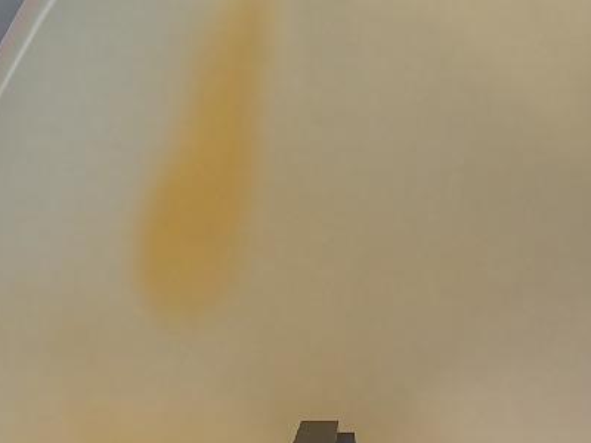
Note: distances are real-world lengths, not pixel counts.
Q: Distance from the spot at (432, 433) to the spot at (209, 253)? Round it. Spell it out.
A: Five centimetres
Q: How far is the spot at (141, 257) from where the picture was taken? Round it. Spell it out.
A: Twenty-three centimetres
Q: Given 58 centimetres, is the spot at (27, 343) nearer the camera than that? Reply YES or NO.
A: YES
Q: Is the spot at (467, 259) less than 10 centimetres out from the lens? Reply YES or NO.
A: NO
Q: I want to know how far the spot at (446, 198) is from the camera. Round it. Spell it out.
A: Twenty-two centimetres
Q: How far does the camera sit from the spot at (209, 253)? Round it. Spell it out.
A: Twenty-three centimetres
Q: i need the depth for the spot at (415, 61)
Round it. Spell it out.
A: Twenty-one centimetres
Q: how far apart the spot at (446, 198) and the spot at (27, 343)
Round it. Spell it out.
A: Seven centimetres
